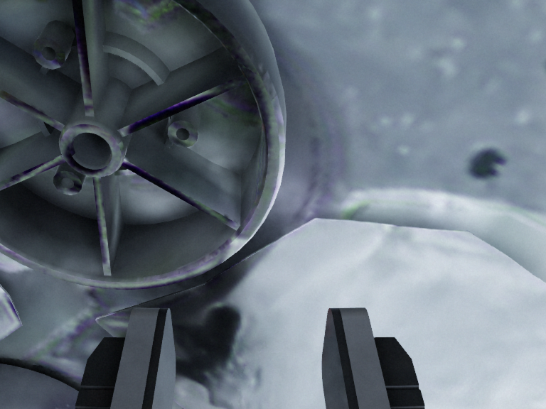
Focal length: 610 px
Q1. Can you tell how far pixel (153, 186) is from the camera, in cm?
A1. The camera is 20.2cm from pixel (153, 186).

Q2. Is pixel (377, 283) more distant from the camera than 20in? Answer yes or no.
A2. no

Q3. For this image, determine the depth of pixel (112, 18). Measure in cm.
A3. Estimated at 17.0cm.

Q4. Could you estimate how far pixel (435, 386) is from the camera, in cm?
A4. The depth is 22.4cm.

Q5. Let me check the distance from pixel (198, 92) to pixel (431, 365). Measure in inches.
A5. roughly 5.1in

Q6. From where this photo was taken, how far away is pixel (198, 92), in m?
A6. Estimated at 0.159m.

